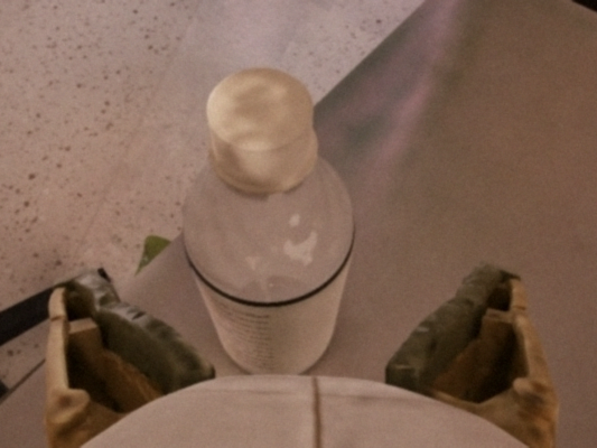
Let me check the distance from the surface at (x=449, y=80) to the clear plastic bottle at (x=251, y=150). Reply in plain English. Roughly 32.3 centimetres.
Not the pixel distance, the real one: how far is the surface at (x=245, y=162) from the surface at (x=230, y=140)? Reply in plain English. Estimated: 0.8 centimetres.
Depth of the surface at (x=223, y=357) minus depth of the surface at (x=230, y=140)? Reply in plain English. by 17.2 centimetres
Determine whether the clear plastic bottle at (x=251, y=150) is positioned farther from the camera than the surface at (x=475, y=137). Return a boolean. false
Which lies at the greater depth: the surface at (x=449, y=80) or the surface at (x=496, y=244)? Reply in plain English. The surface at (x=449, y=80) is more distant.
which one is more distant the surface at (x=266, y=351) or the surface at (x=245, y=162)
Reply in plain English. My answer is the surface at (x=266, y=351).
